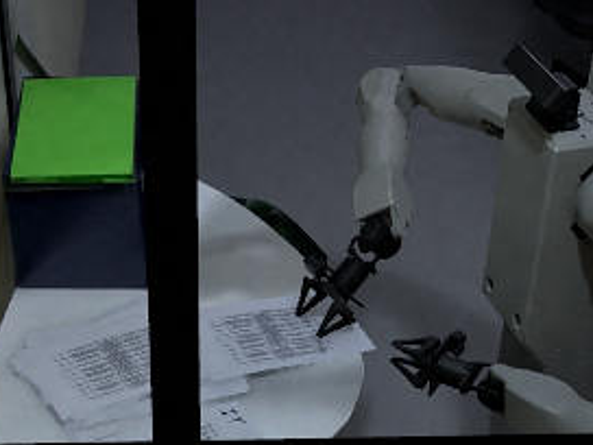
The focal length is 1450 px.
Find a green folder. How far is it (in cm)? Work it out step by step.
Pixel: (62, 127)
Edges: (17, 127), (135, 127)
Size in pixels = 135 - 17 = 118 px
Actual size: about 21.9 cm
Distance = focal length * actual size / size in pixels = 1450 * 21.9 / 118 = 269.1 cm
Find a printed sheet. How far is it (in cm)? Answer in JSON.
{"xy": [88, 363], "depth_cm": 263.9}
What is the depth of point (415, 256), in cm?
433.2
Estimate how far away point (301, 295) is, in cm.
280.2
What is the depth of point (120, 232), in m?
2.76
